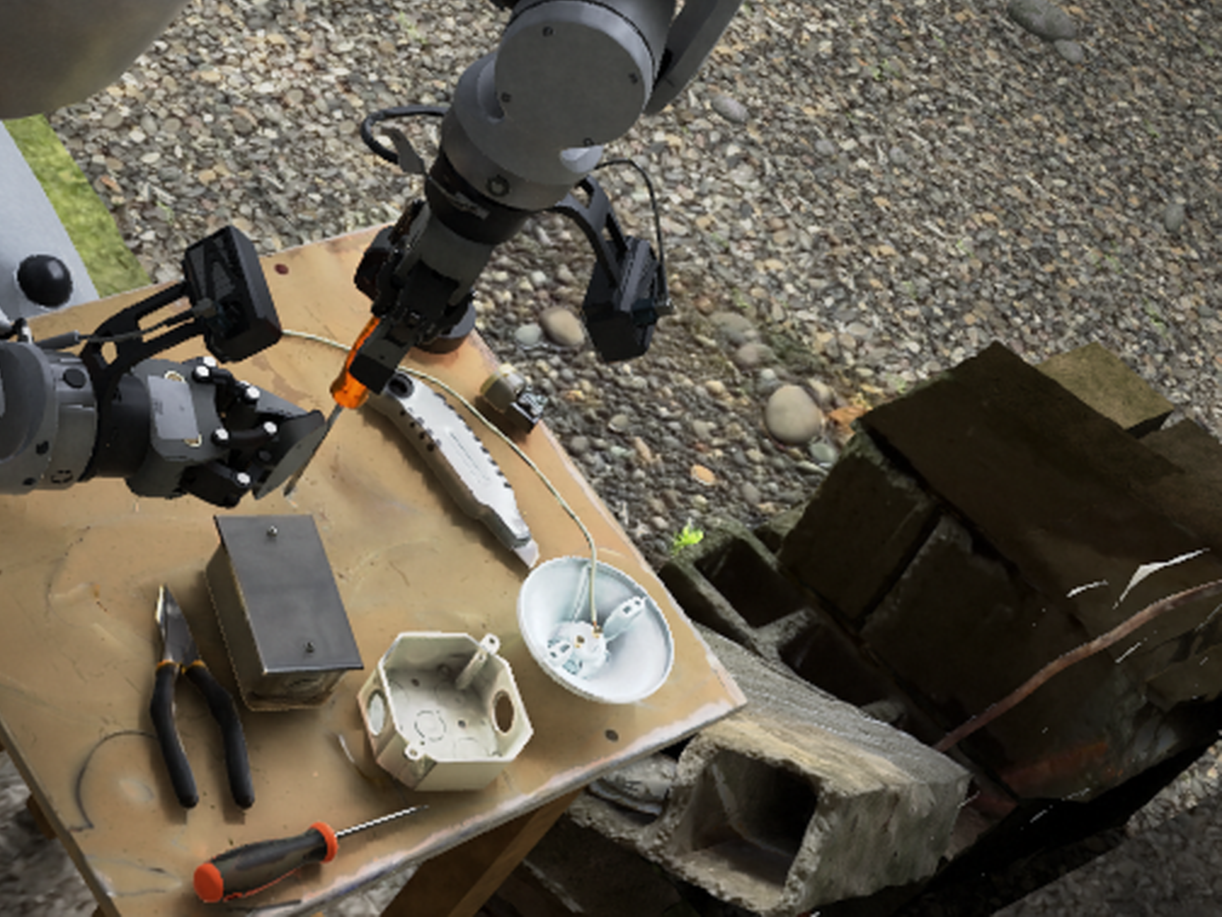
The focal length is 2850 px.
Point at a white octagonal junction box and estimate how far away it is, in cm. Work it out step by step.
Position in the image: (430, 704)
Edge pixels: (421, 633), (466, 788)
Apparent span = √((466 - 421)² + (788 - 633)²) = 161 px
True span ≈ 9.6 cm
Depth = focal length · true span / apparent span = 2850 · 9.6 / 161 = 169.9 cm
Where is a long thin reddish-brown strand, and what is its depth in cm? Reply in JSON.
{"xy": [1140, 617], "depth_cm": 231.7}
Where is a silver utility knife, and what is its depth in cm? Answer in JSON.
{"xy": [461, 450], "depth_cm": 184.2}
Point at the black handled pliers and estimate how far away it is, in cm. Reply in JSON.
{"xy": [224, 704], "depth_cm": 163.8}
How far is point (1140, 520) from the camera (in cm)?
271.6
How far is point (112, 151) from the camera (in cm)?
302.2
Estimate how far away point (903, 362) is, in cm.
337.3
